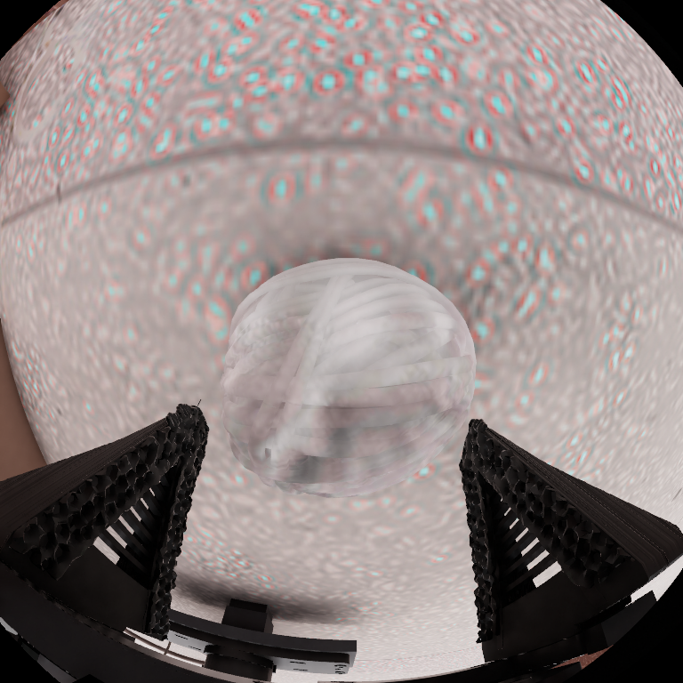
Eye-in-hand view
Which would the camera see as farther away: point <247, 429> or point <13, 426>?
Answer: point <13, 426>
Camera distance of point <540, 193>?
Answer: 0.105 meters
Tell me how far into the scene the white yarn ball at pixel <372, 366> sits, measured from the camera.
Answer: 0.061 meters
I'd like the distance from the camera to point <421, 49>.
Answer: 0.087 meters
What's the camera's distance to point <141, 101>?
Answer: 0.094 meters
